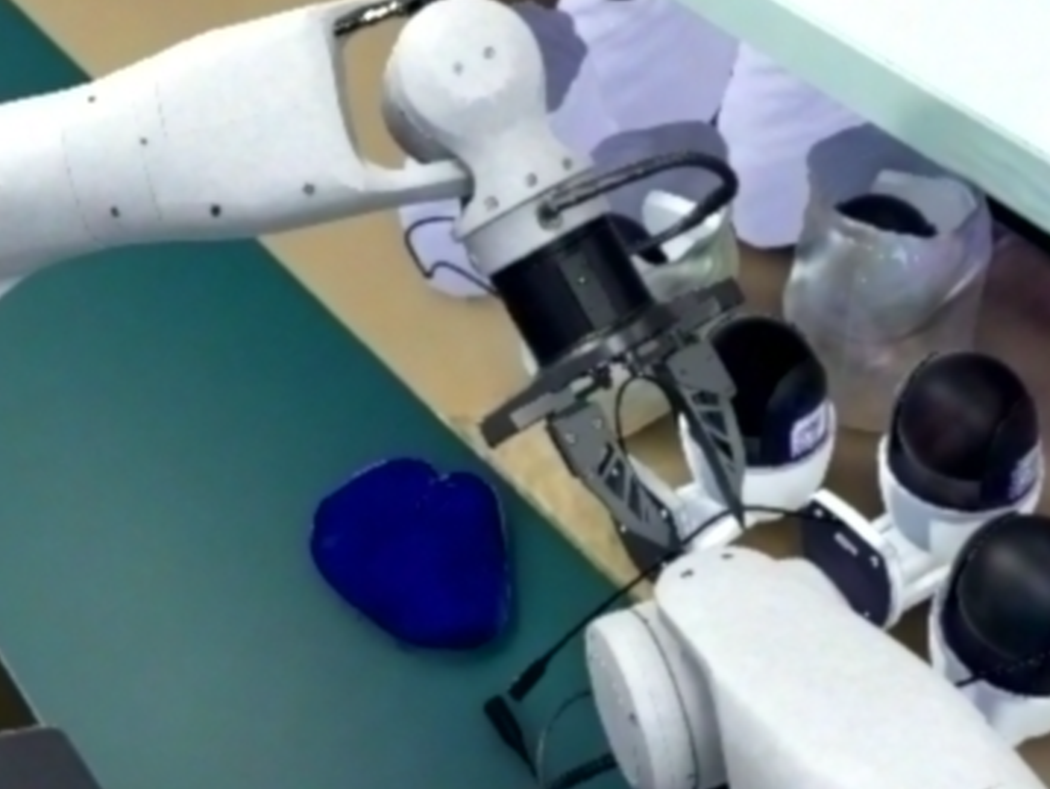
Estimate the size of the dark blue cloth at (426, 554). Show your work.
Physical span ≈ 14.7 cm
Edges: (311, 554), (506, 554)
Span in pixels = 506 - 311 = 195 px
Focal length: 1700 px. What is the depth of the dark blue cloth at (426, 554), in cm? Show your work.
Distance from the camera = focal length × physical span / span in pixels = 1700 × 14.7 / 195 = 128.2 cm
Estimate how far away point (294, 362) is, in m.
1.434
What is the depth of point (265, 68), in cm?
82.6
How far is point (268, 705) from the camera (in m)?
1.182
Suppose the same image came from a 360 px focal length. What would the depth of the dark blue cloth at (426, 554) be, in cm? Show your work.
Distance from the camera = focal length × physical span / span in pixels = 360 × 14.7 / 195 = 27.1 cm
